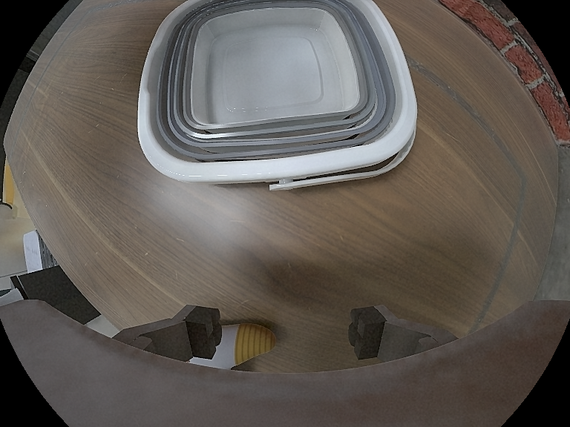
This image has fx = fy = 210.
Point column 406, row 200 and point column 166, row 109: which of them is farther from the lens? Point column 406, row 200 is deeper.
Depth check: is point column 177, row 185 in front of point column 247, row 170 from the camera's point of view? Answer yes or no. No
how far point column 406, row 200 from the open bucket at column 324, row 57 168 millimetres or so.
